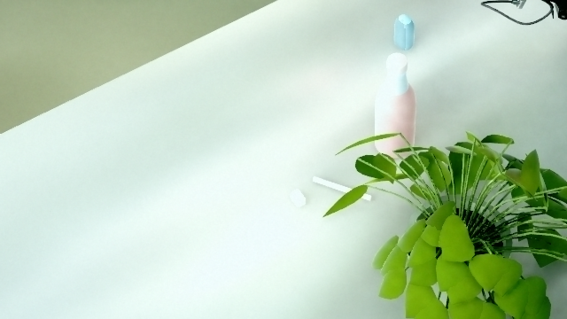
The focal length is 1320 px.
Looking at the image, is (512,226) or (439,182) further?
(439,182)

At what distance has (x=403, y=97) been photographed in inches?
76.09

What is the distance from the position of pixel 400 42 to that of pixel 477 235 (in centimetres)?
47.1

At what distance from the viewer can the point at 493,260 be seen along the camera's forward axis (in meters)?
1.669

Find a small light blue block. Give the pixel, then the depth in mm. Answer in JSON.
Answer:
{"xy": [405, 36], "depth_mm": 2135}

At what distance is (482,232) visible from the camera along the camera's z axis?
5.845 ft

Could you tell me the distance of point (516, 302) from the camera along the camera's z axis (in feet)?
5.536

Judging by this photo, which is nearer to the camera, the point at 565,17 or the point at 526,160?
the point at 526,160

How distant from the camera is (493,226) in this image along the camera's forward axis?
1852 millimetres

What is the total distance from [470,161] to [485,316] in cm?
20.1

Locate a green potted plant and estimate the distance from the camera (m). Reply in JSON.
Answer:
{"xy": [455, 264], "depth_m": 1.693}

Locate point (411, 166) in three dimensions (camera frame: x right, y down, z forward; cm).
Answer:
(17.7, 0.9, 181.8)

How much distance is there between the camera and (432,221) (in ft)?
5.689

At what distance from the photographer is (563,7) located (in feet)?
5.865

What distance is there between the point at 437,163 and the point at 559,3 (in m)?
0.275

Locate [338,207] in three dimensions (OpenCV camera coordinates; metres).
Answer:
(0.082, 0.071, 1.951)

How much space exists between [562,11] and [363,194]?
0.391 meters

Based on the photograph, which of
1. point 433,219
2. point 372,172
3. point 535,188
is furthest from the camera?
point 372,172

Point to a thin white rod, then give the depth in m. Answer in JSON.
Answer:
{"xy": [324, 182], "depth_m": 2.013}

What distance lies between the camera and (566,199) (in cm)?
173.4
